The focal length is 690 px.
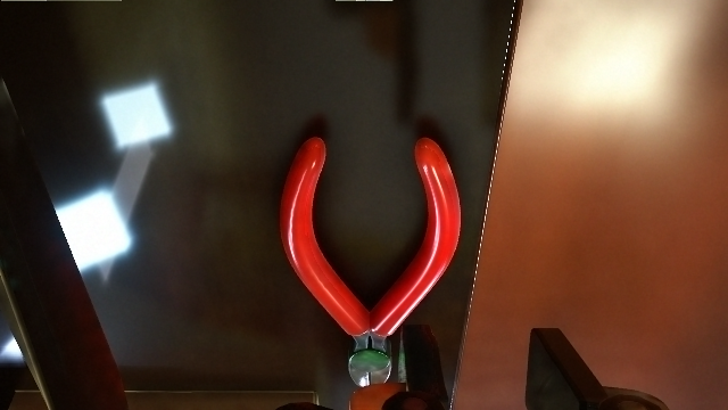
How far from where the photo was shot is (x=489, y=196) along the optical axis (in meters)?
0.197

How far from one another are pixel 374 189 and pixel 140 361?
12.8cm

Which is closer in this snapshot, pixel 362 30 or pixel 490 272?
pixel 362 30

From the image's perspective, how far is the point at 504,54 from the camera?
0.545 ft

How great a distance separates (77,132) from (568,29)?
0.422ft

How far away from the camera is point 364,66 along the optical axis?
0.169 m

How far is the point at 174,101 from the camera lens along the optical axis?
0.178m

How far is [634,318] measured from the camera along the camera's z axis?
0.237 metres

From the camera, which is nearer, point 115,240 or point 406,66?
point 406,66

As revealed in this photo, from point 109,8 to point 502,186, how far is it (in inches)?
4.38

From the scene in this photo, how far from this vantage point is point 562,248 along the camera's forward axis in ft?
0.697

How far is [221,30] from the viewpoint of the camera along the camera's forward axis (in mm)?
163

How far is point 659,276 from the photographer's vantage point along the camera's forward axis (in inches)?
8.69

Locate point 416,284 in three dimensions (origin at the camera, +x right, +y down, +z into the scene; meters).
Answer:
(0.016, 0.024, 0.213)

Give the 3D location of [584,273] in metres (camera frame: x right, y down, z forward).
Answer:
(0.070, 0.022, 0.221)

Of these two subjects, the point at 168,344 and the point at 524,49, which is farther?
the point at 168,344

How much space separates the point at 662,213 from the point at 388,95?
9.0 centimetres
